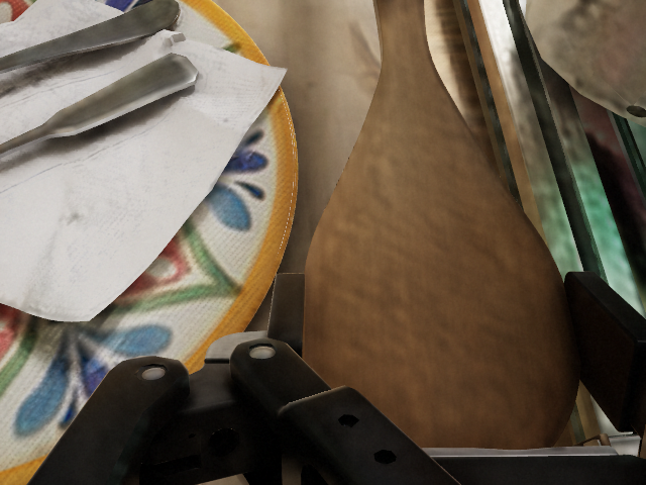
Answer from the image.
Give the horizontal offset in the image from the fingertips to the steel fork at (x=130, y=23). left 0.114 metres
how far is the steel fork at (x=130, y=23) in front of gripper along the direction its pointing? 0.171 metres
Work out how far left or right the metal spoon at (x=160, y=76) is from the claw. left 0.096 metres
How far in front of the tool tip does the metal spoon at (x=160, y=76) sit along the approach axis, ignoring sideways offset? 0.143 metres
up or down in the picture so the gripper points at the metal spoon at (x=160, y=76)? up
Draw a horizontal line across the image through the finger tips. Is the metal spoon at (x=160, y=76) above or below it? above
